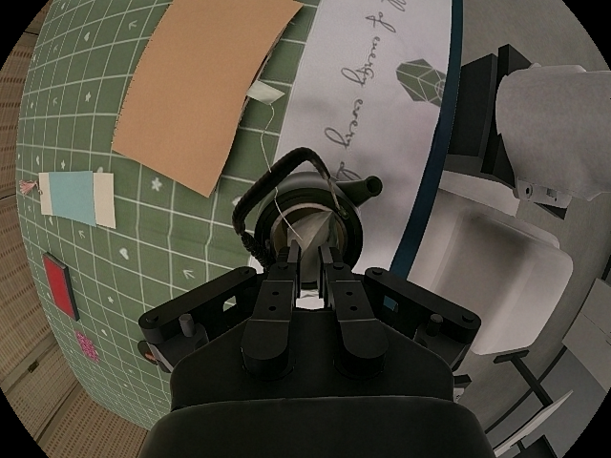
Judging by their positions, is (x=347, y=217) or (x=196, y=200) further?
(x=196, y=200)

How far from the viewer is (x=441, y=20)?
0.505ft

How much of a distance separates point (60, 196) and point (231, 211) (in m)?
0.285

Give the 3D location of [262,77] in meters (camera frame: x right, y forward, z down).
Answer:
(-0.039, 0.183, -0.138)

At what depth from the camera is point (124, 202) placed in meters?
0.218

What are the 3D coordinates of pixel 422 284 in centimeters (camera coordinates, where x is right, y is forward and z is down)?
(24.6, 44.8, 11.7)

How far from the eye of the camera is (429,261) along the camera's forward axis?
0.435 meters

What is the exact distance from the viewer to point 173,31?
0.152m

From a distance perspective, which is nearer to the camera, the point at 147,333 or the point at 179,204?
the point at 147,333

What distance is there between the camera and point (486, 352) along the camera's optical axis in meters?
0.267

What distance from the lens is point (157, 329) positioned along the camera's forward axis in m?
0.065

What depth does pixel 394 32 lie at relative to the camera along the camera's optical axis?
165 millimetres

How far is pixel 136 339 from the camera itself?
288 mm

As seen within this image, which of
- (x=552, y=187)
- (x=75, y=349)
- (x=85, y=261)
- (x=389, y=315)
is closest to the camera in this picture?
(x=389, y=315)

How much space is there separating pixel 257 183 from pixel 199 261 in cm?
15.5

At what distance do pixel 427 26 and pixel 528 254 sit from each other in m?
0.313

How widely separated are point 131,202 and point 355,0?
1.061 ft
